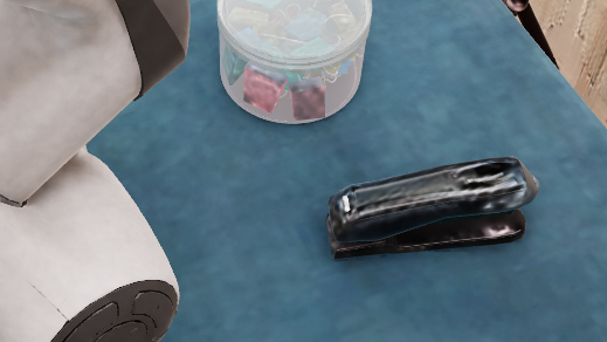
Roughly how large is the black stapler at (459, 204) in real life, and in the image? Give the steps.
Actual size ≈ 12.1 cm
Edges: (325, 220), (536, 196)
Size in the image = √((536 − 325)² + (220 − 196)²) = 212 px
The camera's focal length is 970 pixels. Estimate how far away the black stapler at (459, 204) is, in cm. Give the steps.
Distance from the camera = focal length × actual size ÷ size in the image = 970 × 12.1 ÷ 212 = 55.4 cm
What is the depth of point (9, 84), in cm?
34.7
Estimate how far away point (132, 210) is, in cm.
42.7
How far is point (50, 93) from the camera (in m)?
0.354
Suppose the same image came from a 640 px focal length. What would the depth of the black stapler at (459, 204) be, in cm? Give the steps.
Distance from the camera = focal length × actual size ÷ size in the image = 640 × 12.1 ÷ 212 = 36.5 cm
